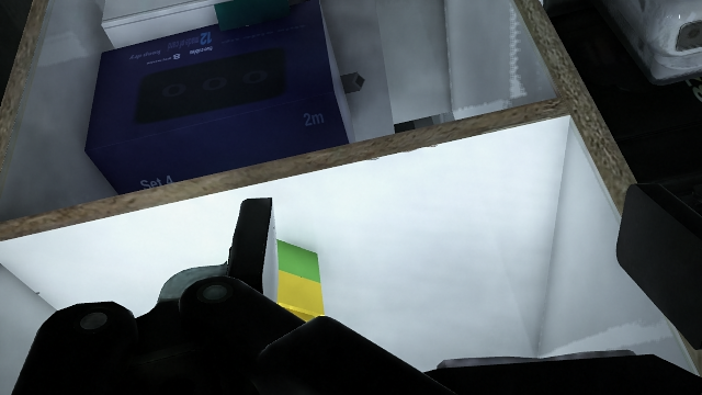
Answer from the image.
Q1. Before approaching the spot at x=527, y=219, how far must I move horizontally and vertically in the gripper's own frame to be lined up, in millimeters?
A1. right by 85 millimeters and down by 89 millimeters

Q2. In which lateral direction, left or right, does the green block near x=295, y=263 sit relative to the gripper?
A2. left

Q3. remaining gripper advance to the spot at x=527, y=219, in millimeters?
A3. 157 millimeters

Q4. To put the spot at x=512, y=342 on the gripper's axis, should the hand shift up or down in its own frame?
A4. down

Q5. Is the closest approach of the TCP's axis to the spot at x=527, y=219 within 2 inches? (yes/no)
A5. no

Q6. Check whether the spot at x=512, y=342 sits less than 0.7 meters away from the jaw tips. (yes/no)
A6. yes

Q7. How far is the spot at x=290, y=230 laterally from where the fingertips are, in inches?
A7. left by 1.8 inches

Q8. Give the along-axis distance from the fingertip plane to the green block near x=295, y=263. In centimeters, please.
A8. 13.9 centimeters

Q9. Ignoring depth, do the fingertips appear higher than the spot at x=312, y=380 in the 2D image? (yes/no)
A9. yes

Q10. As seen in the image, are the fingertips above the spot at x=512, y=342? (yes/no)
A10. yes

